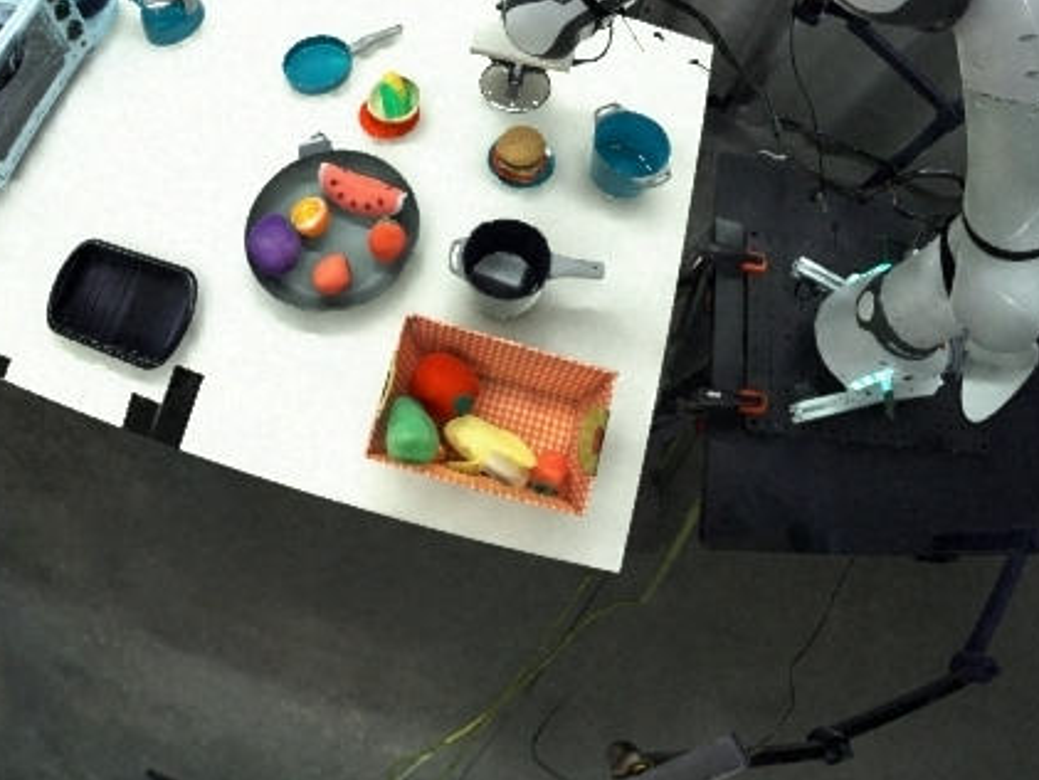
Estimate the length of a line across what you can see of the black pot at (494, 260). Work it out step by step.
Physical span ≈ 11.2 cm
Opposite edges: (506, 220), (537, 293)
Apparent span = √((537 − 506)² + (293 − 220)²) = 79 px
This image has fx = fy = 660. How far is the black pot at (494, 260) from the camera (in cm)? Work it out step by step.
Distance = focal length × physical span / apparent span = 660 × 11.2 / 79 = 93.6 cm
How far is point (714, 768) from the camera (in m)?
0.45
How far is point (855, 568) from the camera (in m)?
1.66
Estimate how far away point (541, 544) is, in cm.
81.8
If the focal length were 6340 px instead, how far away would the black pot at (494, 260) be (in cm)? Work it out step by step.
Distance = focal length × physical span / apparent span = 6340 × 11.2 / 79 = 898.8 cm
